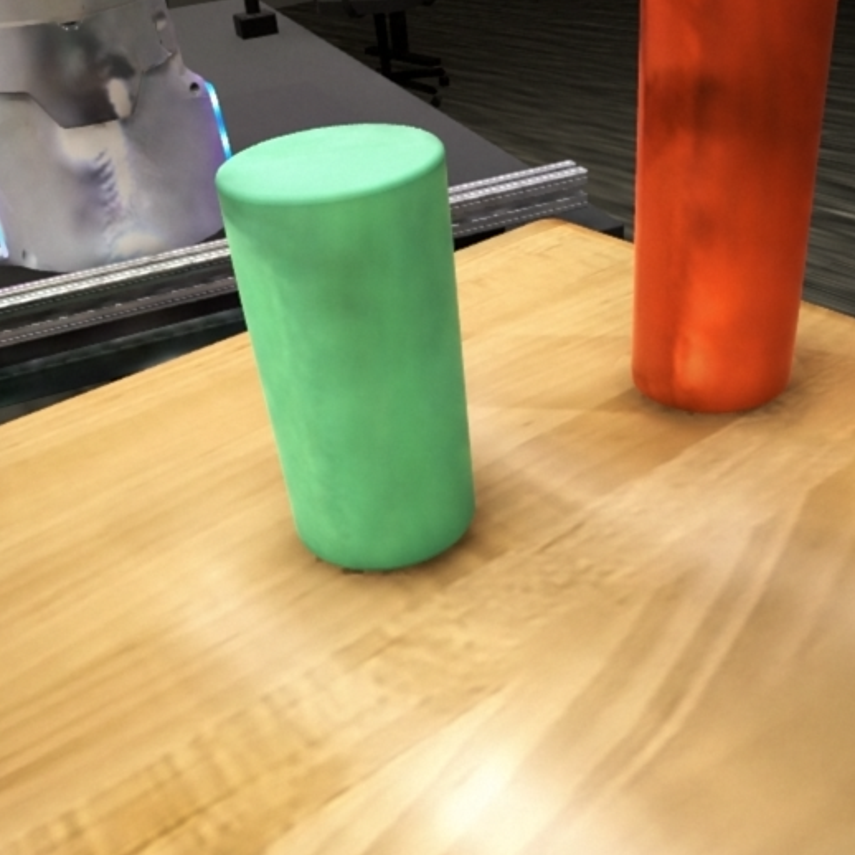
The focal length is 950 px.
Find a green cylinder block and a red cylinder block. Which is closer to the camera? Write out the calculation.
Green cylinder block: pixel (335, 291), depth ≈ 15.0 cm
Red cylinder block: pixel (703, 165), depth ≈ 18.5 cm
Compare the depths: 15.0 < 18.5
Closer to the camera: green cylinder block
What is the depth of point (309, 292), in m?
0.15
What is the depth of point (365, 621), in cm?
17.2
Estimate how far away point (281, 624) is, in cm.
17.4
